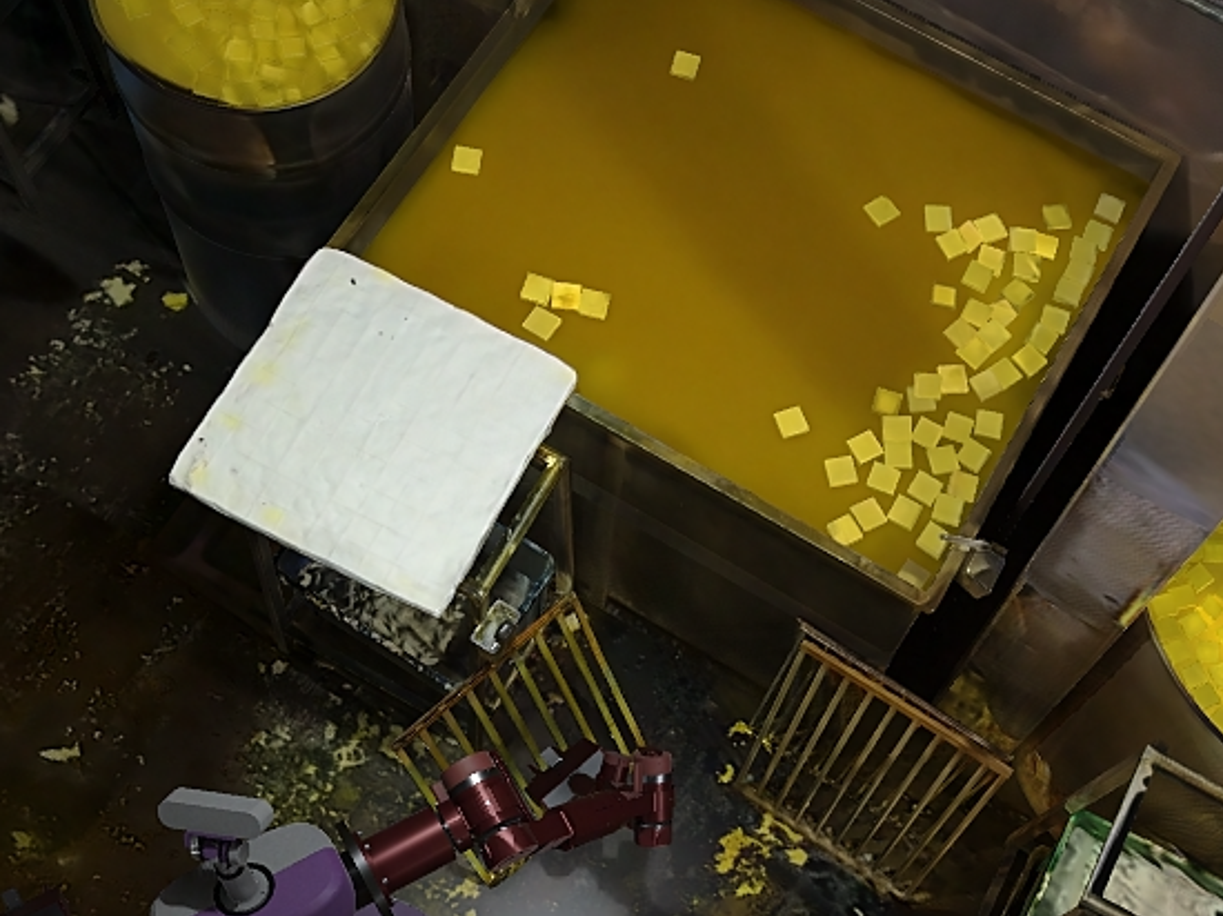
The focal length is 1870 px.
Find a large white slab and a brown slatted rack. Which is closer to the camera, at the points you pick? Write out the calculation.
Large white slab: at (345, 396), depth ≈ 323.1 cm
Brown slatted rack: at (941, 730), depth ≈ 357.8 cm
Depths: 323.1 < 357.8
Closer: large white slab
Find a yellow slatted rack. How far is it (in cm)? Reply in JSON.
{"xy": [463, 743], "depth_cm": 363.1}
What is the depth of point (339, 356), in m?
3.25
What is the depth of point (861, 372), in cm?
352.4
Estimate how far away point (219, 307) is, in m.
4.15
